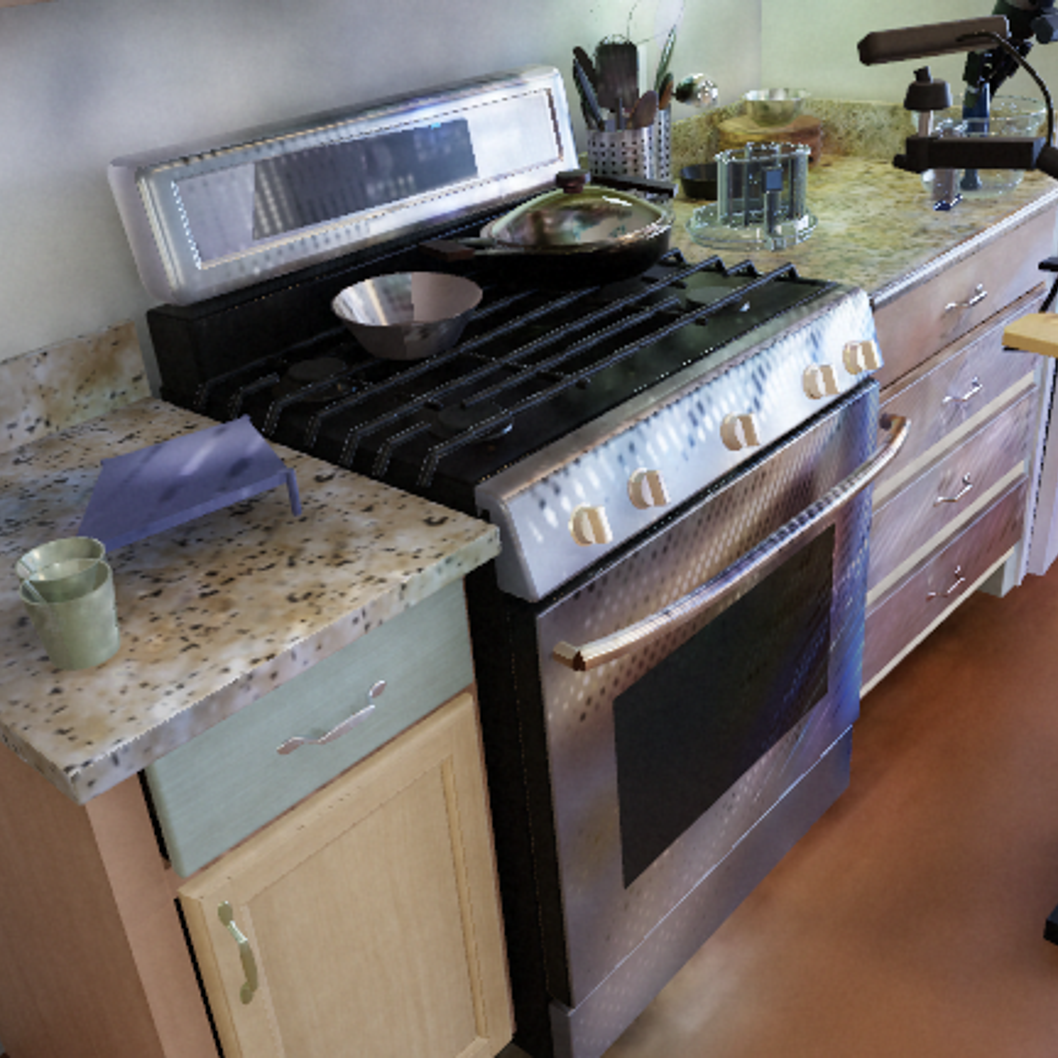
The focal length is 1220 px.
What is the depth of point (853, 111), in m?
2.363
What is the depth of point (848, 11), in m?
2.310
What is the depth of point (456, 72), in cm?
189.8
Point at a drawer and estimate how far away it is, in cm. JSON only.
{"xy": [909, 510], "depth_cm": 204.9}
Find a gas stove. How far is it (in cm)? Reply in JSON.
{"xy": [559, 385], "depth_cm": 138.2}
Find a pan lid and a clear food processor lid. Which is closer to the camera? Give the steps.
Pan lid: pixel (601, 209), depth ≈ 168.0 cm
Clear food processor lid: pixel (723, 219), depth ≈ 190.8 cm
Depths: 168.0 < 190.8
Closer: pan lid
